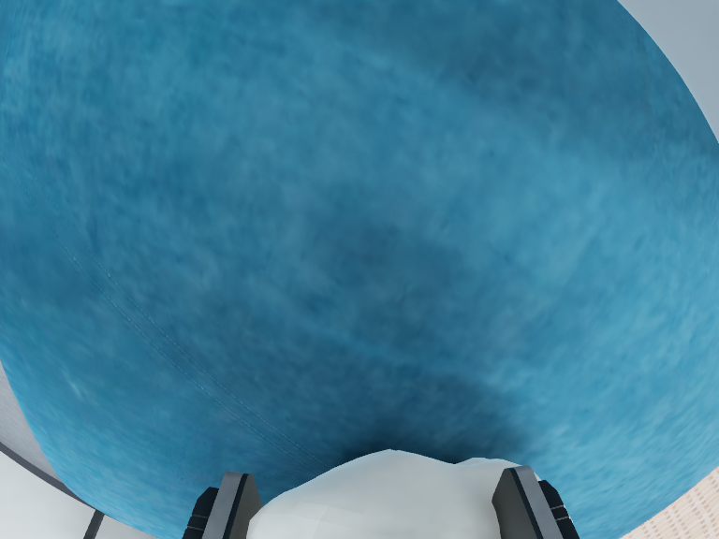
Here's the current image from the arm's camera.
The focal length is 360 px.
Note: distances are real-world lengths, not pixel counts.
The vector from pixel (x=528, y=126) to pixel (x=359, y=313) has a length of 77 millimetres.
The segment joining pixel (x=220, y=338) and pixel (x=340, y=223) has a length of 64 millimetres.
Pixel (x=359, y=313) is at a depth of 117 millimetres.
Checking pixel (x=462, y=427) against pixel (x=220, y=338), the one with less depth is pixel (x=220, y=338).
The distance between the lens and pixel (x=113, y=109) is 84 millimetres.
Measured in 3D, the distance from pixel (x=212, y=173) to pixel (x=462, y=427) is 142 millimetres.
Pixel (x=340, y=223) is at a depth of 102 millimetres.
